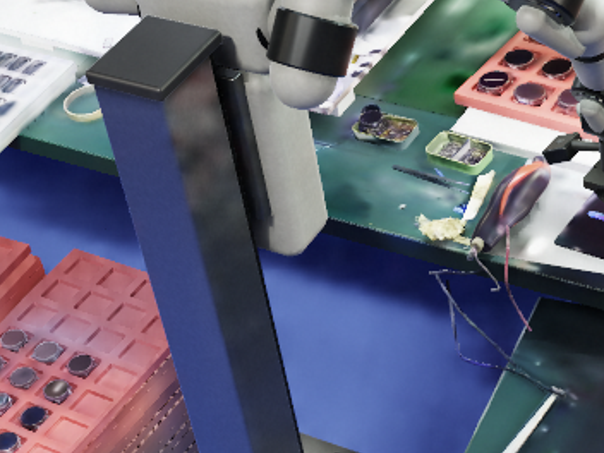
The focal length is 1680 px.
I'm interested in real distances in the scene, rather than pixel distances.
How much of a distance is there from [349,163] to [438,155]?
139 millimetres

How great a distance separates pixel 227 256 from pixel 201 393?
0.786ft

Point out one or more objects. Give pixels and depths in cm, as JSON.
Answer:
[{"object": "white sheet", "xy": [515, 143], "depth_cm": 246.4}]

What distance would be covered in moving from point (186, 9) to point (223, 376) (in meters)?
0.487

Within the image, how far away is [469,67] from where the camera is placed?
104.66 inches

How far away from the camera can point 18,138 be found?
2.717 meters

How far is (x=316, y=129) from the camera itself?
2595 mm

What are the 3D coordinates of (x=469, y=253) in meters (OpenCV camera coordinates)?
(0.226, 0.036, 2.277)

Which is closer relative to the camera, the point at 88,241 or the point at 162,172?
the point at 162,172

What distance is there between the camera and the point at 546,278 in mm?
2261

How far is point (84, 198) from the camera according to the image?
12.441 feet

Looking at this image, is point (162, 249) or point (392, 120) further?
point (392, 120)

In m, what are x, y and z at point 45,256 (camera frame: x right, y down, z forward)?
(-0.556, 0.065, 3.653)

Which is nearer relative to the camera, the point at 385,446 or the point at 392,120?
the point at 392,120

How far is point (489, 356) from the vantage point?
3208mm

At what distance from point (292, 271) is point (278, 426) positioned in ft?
3.939

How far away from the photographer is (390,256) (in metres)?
3.475

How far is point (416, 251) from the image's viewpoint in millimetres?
2369
